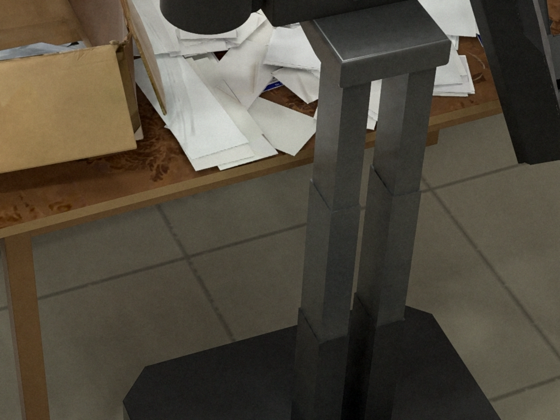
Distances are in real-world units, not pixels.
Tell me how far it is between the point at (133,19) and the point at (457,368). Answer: Approximately 90 cm.
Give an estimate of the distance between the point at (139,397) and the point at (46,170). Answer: It's about 53 cm.
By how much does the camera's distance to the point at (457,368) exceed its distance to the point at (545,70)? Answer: About 56 cm further away.
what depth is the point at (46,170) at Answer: 219 cm.
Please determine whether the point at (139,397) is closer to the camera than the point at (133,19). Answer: No
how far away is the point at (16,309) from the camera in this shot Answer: Maybe 226 cm.
